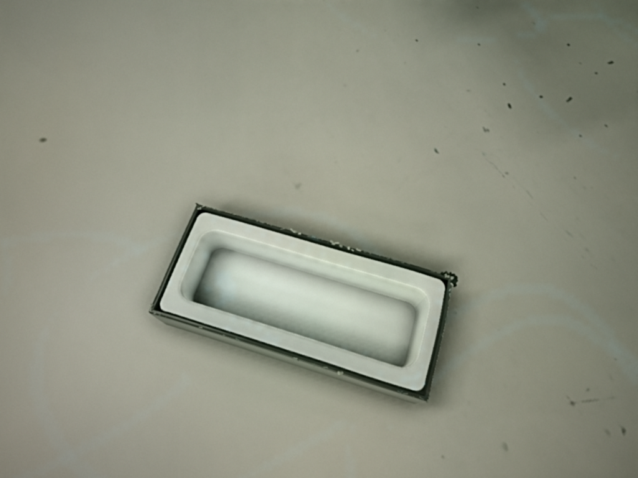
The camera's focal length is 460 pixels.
So how far is the spot at pixel (x=196, y=297) from the open box near (x=267, y=305)? approximately 1.2 in
What's the z-distance of the open box near (x=267, y=305) from the camera? approximately 7.5 in
Along the viewing direction, how far away is the spot at pixel (x=196, y=297)? approximately 7.5 in
Say the depth of the spot at pixel (x=141, y=132). approximately 8.9 in
